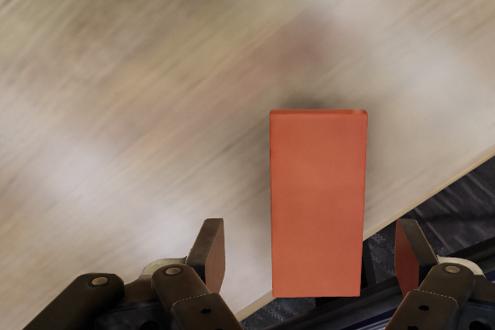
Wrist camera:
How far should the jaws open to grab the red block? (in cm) ~3.6 cm.
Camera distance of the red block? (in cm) ~22.3 cm.
